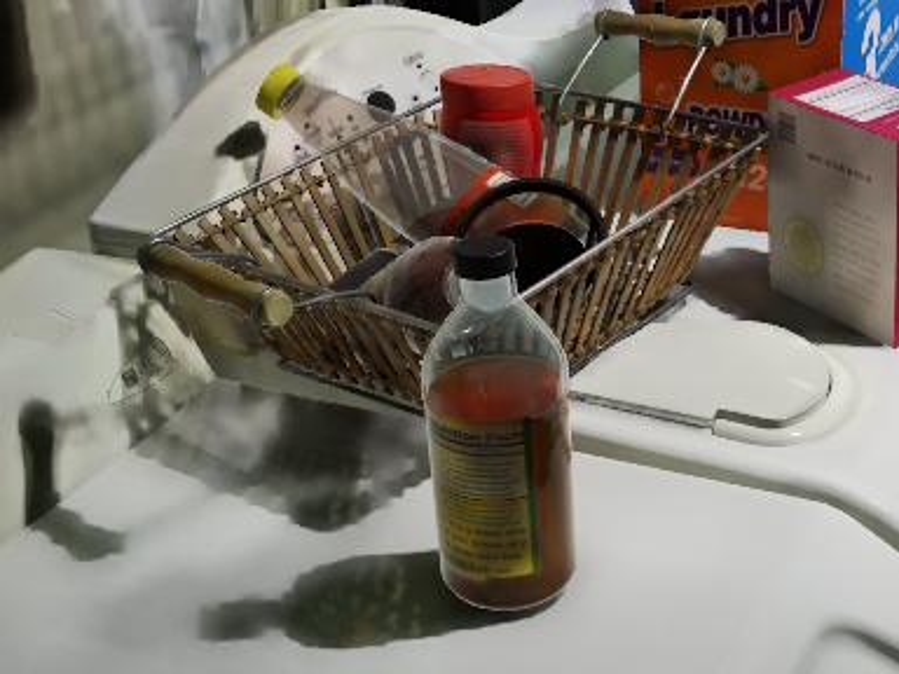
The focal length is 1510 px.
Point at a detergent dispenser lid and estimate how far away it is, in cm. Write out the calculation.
Pixel: (719, 361)
Edges: (590, 362), (828, 380)
Span in the image = sqrt((828 - 590)^2 + (380 - 362)^2) = 239 px
Physical span: about 14.8 cm
Distance from the camera = focal length * physical span / span in the image = 1510 * 14.8 / 239 = 93.5 cm
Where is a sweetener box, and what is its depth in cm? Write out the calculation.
Pixel: (869, 162)
Edges: (869, 77), (869, 336)
Span in the image = 336 - 77 = 259 px
Physical span: about 17.2 cm
Distance from the camera = focal length * physical span / span in the image = 1510 * 17.2 / 259 = 100.3 cm
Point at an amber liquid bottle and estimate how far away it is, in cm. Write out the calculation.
Pixel: (495, 459)
Edges: (428, 445), (571, 438)
Span in the image = sqrt((571 - 428)^2 + (445 - 438)^2) = 143 px
Physical span: about 6.9 cm
Distance from the camera = focal length * physical span / span in the image = 1510 * 6.9 / 143 = 72.9 cm
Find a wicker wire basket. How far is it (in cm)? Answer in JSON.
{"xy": [666, 274], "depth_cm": 98.8}
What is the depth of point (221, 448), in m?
0.909
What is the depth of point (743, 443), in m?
0.886
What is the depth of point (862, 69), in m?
1.128
